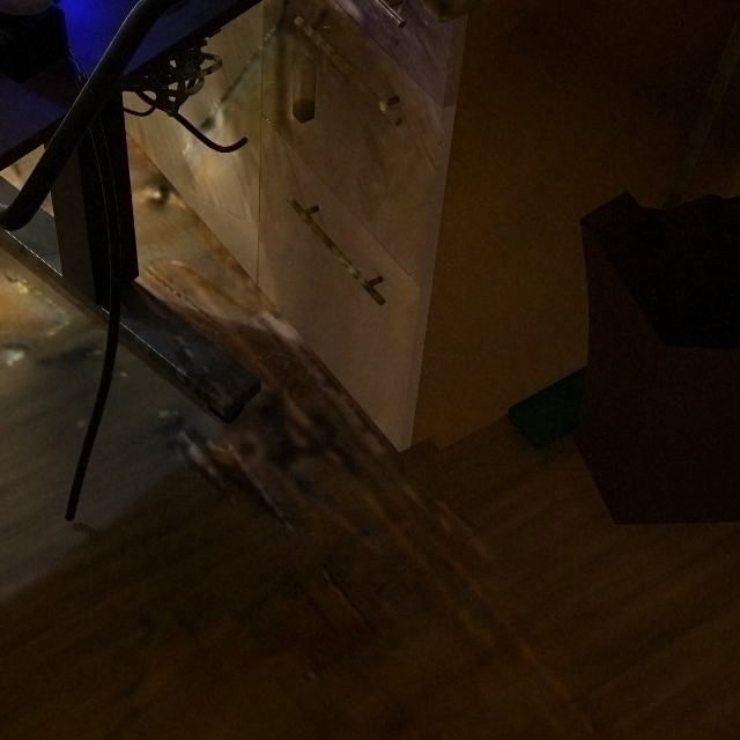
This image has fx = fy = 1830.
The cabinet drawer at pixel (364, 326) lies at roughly 2.38 m from the camera.
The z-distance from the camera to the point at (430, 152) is 2.04 m.
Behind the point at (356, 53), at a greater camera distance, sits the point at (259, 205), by 0.42 m.
